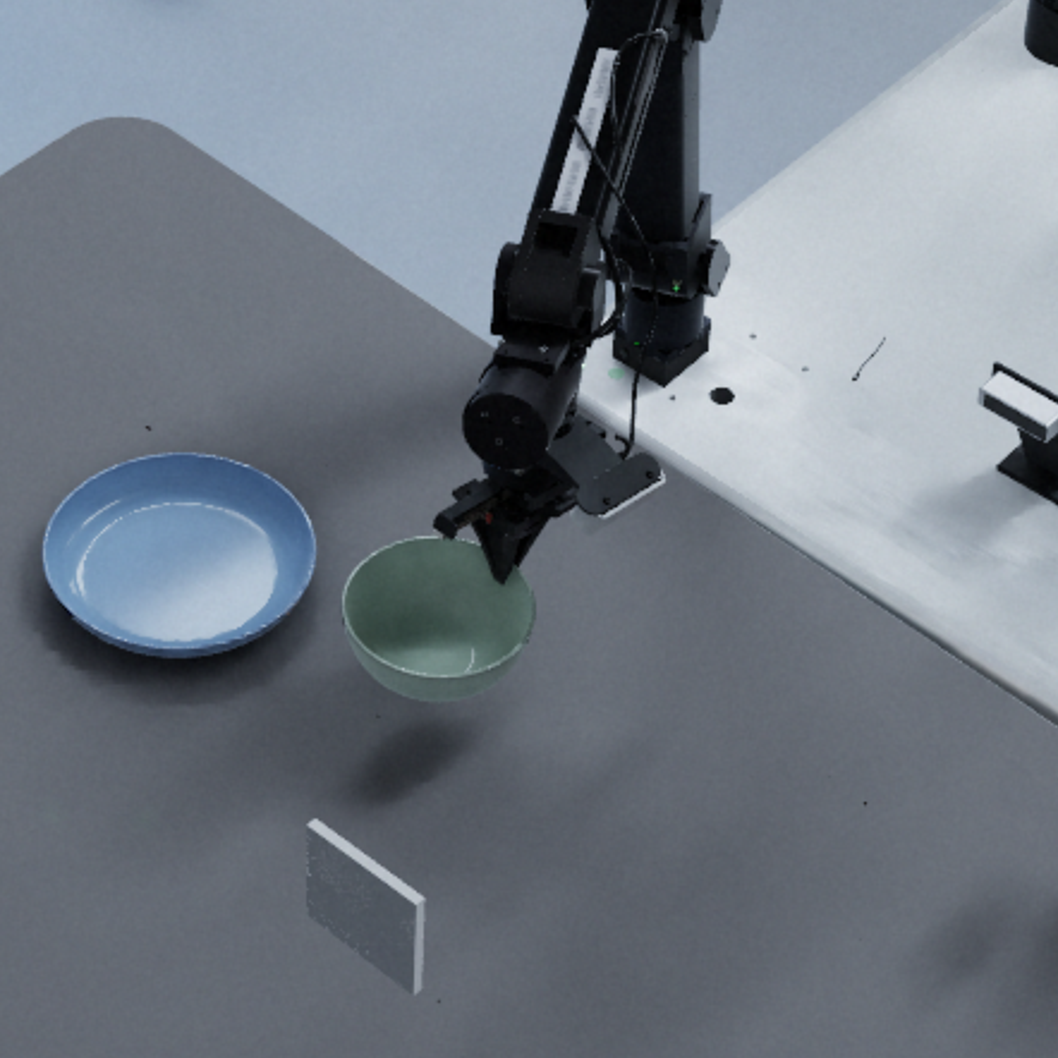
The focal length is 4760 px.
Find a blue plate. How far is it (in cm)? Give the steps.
Location: (104, 554)
Opposite edges: (43, 555), (315, 555)
Apparent size = 315 - 43 = 272 px
Real size ≈ 19.6 cm
Depth = focal length × real size / apparent size = 4760 × 19.6 / 272 = 343.0 cm
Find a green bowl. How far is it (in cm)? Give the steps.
Location: (424, 635)
Opposite edges: (342, 618), (535, 618)
Apparent size = 535 - 342 = 193 px
Real size ≈ 13.3 cm
Depth = focal length × real size / apparent size = 4760 × 13.3 / 193 = 328.0 cm
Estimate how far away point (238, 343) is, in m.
3.620
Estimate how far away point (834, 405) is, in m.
3.577
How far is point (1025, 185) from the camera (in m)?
3.744
